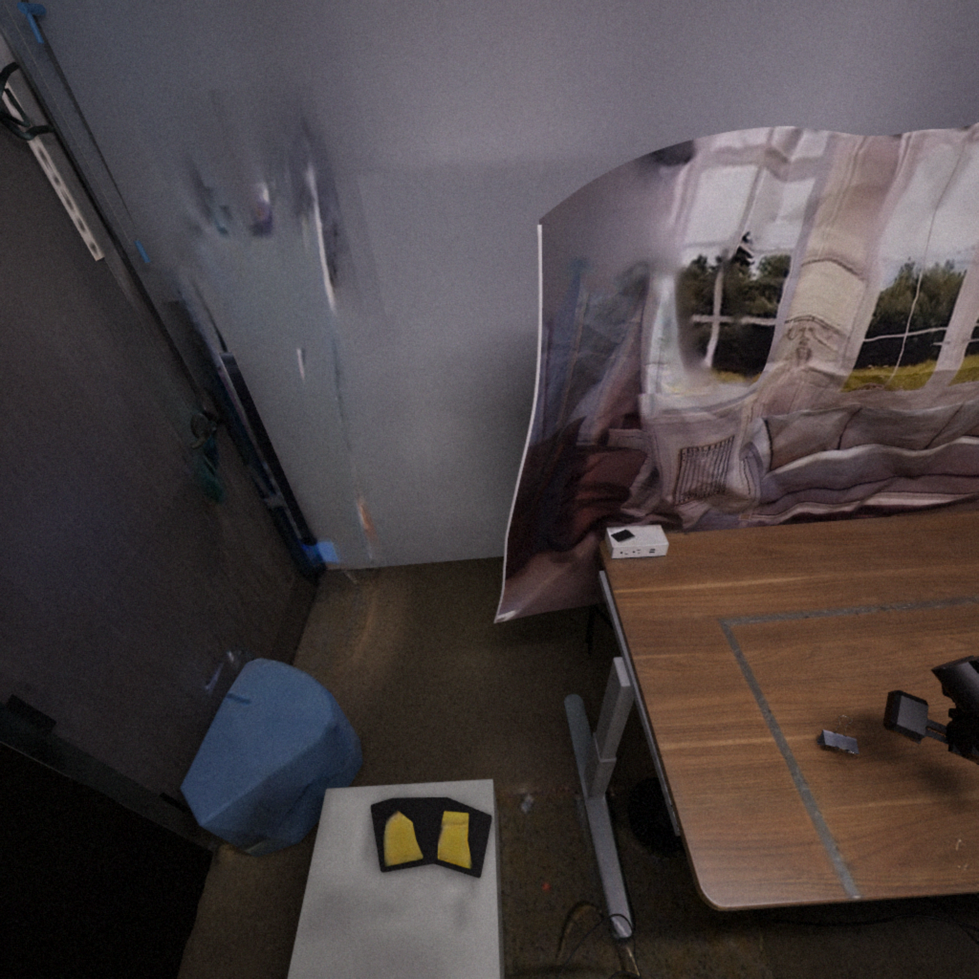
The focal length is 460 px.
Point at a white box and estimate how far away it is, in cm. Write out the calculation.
Pixel: (625, 544)
Endpoints: (606, 543), (667, 540)
Apparent size = √((667 − 606)² + (543 − 540)²) = 61 px
Actual size ≈ 14.9 cm
Depth = focal length × actual size / apparent size = 460 × 14.9 / 61 = 112.4 cm
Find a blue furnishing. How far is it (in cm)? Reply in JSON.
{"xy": [248, 773], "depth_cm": 127.7}
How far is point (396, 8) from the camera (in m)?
1.05
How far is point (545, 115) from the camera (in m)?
1.19
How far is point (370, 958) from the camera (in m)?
1.05
